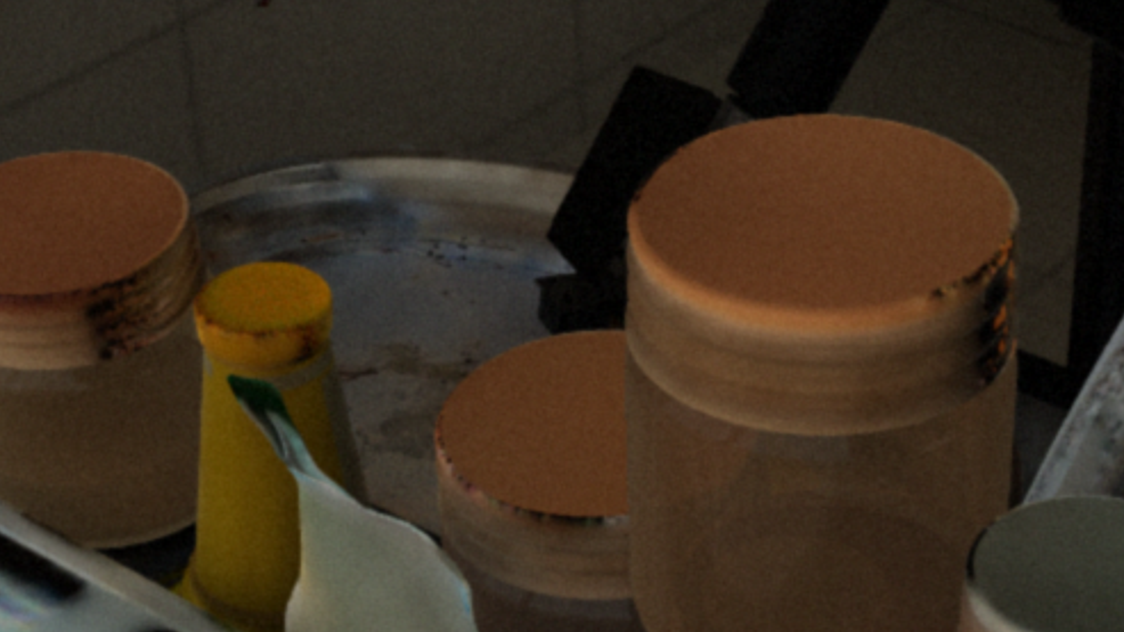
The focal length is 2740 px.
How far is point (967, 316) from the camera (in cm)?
41.9
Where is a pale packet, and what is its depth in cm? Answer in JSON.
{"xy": [388, 594], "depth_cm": 52.8}
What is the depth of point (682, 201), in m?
0.44
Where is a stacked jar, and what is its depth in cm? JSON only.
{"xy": [794, 395], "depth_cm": 42.0}
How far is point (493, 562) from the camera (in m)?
0.53
